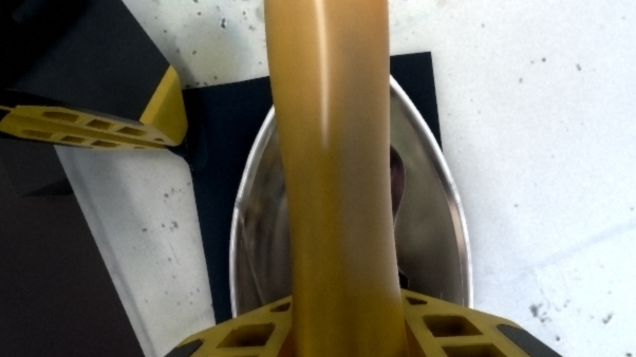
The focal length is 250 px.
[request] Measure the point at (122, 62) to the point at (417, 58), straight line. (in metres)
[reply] roughly 0.15 m
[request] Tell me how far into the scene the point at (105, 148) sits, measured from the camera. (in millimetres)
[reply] Roughly 155 mm from the viewpoint.
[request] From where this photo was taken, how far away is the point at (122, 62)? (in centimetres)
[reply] About 12 cm.
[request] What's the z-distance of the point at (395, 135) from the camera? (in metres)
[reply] 0.12 m or so.
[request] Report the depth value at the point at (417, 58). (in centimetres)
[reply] Roughly 15 cm from the viewpoint.
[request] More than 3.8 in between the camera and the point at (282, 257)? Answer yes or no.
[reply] Yes.
